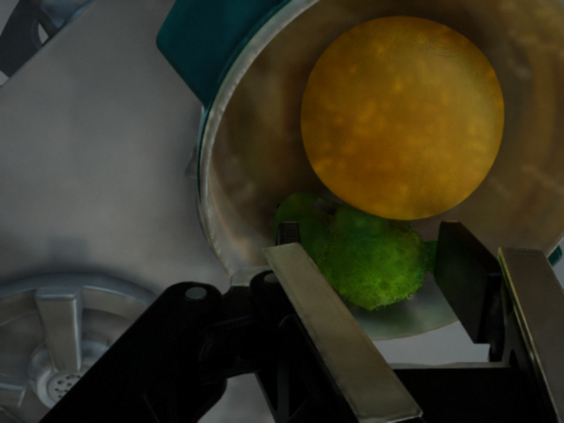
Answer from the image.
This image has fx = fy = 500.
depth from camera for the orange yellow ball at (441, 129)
Close to 13.6 cm.
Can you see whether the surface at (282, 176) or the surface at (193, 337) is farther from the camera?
That's the surface at (282, 176).
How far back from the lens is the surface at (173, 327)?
I'd estimate 10.1 cm.
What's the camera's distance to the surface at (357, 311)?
The depth is 18.6 cm.
